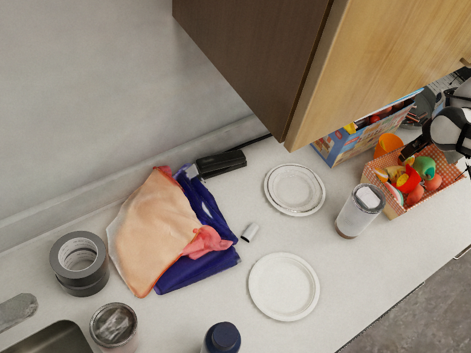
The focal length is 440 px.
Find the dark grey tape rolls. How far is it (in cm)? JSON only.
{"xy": [93, 240], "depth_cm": 95.5}
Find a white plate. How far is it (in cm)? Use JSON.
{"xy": [298, 291], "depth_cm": 109.5}
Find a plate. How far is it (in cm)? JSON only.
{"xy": [282, 187], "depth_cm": 124.3}
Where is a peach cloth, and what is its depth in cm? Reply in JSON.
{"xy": [160, 219], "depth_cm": 104.2}
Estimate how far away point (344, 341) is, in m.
1.055
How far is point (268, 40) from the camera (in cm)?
59.2
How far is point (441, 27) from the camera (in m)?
0.655
